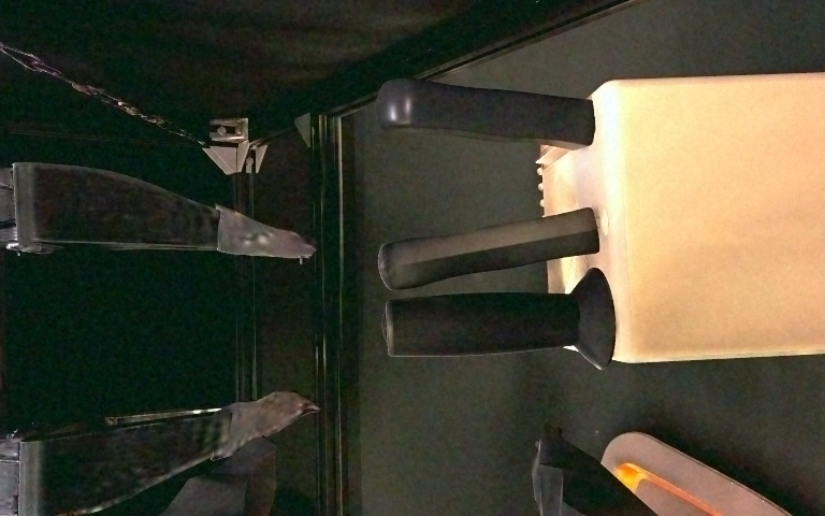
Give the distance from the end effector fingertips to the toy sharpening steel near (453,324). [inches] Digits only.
1.5
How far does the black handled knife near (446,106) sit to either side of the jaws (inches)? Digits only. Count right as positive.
0.4
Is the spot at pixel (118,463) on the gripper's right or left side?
left
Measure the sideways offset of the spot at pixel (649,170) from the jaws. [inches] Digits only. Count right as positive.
2.3
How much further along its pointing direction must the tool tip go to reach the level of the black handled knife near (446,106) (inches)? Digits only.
2.7
